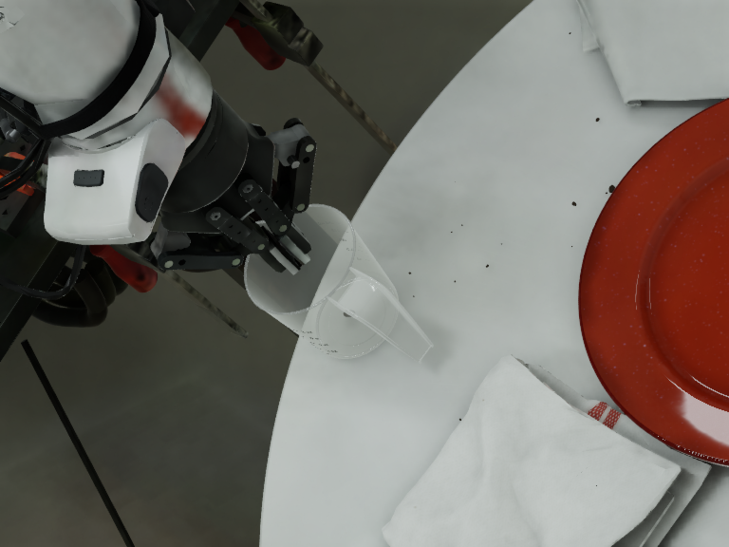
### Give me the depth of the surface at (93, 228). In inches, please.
approx. 37 inches

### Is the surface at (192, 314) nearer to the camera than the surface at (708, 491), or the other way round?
the surface at (708, 491)

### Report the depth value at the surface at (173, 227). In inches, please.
approx. 41 inches

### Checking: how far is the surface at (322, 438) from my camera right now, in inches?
approx. 45 inches

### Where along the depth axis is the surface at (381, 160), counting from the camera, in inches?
approx. 89 inches

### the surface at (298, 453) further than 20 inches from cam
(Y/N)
Y

